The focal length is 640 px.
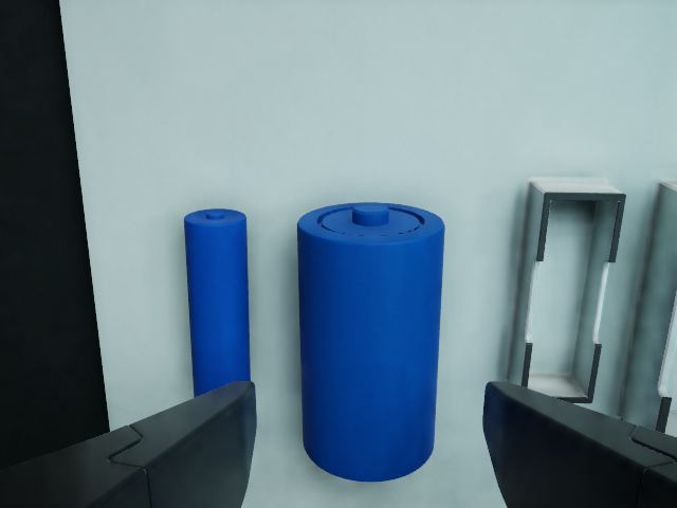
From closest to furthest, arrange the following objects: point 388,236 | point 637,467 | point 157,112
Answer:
1. point 637,467
2. point 388,236
3. point 157,112

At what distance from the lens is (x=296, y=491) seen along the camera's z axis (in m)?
0.187

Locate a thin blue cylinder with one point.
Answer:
[217, 275]

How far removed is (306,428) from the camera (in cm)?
15.3

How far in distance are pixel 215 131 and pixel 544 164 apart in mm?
80

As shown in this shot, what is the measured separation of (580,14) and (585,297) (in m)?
0.069

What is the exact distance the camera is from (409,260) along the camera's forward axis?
131mm

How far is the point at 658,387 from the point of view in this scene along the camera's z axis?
15.6cm

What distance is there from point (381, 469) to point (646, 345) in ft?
0.245

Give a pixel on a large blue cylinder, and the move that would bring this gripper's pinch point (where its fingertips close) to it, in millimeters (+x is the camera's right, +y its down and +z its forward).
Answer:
[353, 398], offset (-3, 3, 15)

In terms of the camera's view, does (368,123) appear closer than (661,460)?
No

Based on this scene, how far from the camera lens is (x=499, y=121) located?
152mm

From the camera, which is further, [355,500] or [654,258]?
[355,500]

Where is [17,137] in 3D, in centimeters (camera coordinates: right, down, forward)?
(-8.1, -2.9, 16.1)

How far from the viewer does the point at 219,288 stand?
5.95 inches

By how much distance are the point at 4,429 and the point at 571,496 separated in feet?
0.546

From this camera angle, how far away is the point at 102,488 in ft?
0.206

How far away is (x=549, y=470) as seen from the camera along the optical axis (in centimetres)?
9.2

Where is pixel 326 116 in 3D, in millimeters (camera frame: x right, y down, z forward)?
(-3, -33, 152)
